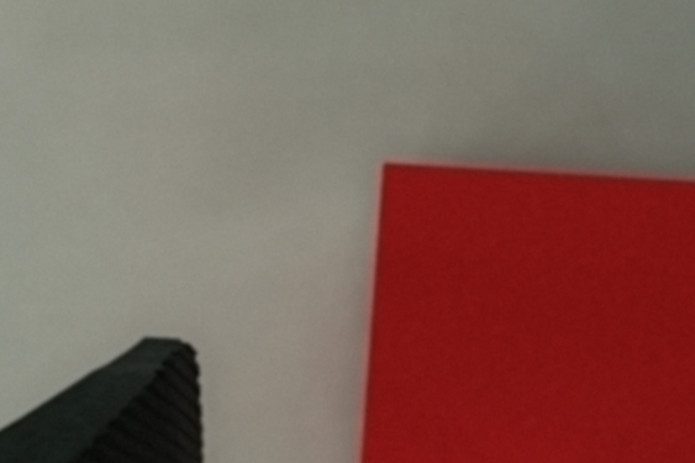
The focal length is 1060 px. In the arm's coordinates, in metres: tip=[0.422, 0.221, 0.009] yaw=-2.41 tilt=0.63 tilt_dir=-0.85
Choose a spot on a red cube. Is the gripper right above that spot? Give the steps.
Red cube: pixel (609, 375)
Spot straight below the gripper: (535, 450)
Error right in the picture ≈ 0.009 m
Error up in the picture ≈ 0.010 m
Picture right, in the arm's axes = (cos(yaw), sin(yaw)) = (cos(-2.41), sin(-2.41)) = (-0.744, -0.668)
Picture up, in the arm's axes = (-sin(yaw), cos(yaw)) = (0.668, -0.744)
Move = error right · picture right + error up · picture up = 0.009 · (-0.744, -0.668) + 0.010 · (0.668, -0.744) = (0.000, -0.013) m
New position = tip + move = (0.422, 0.221) + (0.000, -0.013) = (0.422, 0.208) m
Distance to move = √(0.000² + (-0.013)²) = 0.013 m
Lined up (within 0.02 m)? 0.013 < 0.02, so yes
